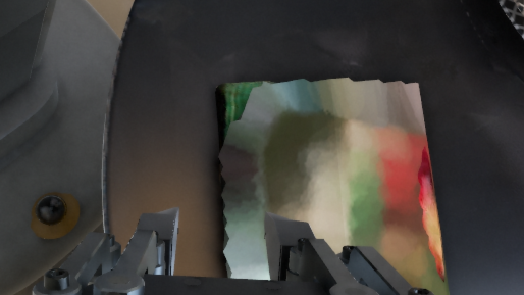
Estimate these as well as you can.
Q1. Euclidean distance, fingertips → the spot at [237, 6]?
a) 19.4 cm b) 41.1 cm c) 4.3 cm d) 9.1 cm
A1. a) 19.4 cm

